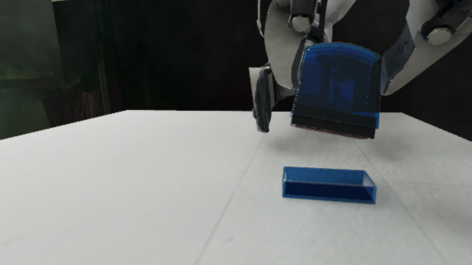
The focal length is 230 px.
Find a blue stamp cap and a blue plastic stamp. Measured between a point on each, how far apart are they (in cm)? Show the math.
Blue stamp cap: pixel (314, 178), depth ≈ 14.3 cm
Blue plastic stamp: pixel (331, 68), depth ≈ 13.6 cm
Offset in the image plane ≈ 6.8 cm
Depth offset = 14.3 - 13.6 = 0.7 cm
Straight-line distance = sqrt(offset in the image plane^2 + depth offset^2) = sqrt(6.8^2 + 0.7^2) = 6.8 cm
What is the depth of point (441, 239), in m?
0.095
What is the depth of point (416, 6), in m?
0.103
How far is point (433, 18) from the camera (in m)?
0.089
